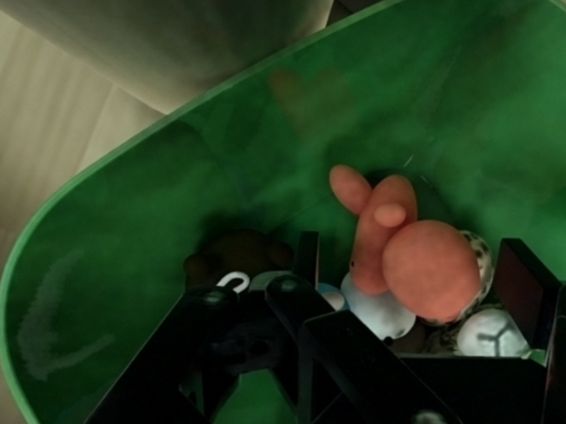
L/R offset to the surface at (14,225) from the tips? 163 millimeters to the left, more or less.
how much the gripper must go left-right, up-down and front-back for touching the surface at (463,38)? 19 millimeters to the right, 78 millimeters up and 10 millimeters forward.
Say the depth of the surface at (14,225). 191 millimeters or so.
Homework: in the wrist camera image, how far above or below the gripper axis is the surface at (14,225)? 3 millimeters up relative to the gripper axis.
